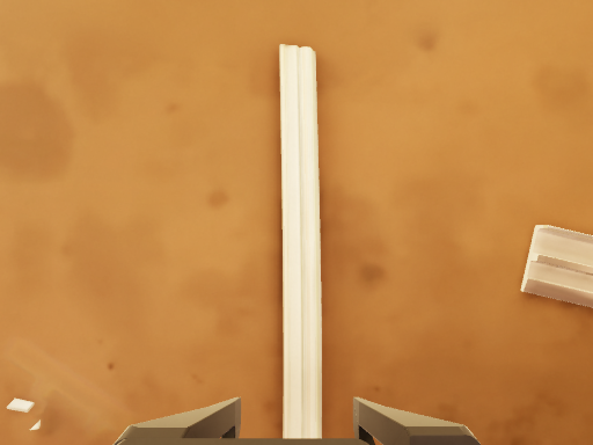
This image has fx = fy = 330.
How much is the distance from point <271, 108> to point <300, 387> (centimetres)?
Approx. 17.3 cm

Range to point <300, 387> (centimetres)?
Approx. 19.9 cm

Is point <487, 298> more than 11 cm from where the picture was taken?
Yes

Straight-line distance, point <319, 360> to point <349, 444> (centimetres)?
Approx. 12.0 cm

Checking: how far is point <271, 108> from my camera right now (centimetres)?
Approx. 21.4 cm

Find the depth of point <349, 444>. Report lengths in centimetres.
Approx. 8.7 cm

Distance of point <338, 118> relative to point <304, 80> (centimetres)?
Approx. 3.2 cm

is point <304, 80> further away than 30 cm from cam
No

